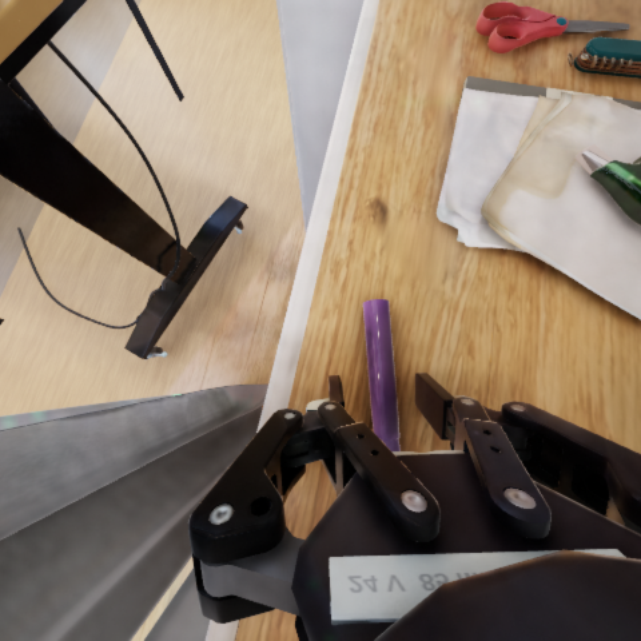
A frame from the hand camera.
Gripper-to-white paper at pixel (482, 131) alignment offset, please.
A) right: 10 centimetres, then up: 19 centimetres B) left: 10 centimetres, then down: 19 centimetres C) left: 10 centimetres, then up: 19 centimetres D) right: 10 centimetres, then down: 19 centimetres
A
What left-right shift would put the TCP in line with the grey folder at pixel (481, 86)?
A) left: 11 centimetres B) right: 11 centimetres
B
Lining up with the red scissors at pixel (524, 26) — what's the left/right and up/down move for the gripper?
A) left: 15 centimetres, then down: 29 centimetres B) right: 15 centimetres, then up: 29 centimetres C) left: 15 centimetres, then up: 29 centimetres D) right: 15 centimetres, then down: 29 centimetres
B
